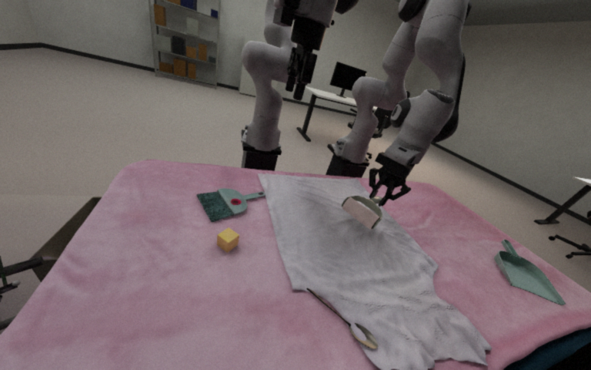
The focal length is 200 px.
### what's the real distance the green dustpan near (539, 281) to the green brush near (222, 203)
996 mm

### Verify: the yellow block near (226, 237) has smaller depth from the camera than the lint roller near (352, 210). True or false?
true

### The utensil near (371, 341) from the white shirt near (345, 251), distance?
196 mm

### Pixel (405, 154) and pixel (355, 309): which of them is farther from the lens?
pixel (405, 154)

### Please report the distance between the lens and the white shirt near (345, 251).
523 mm

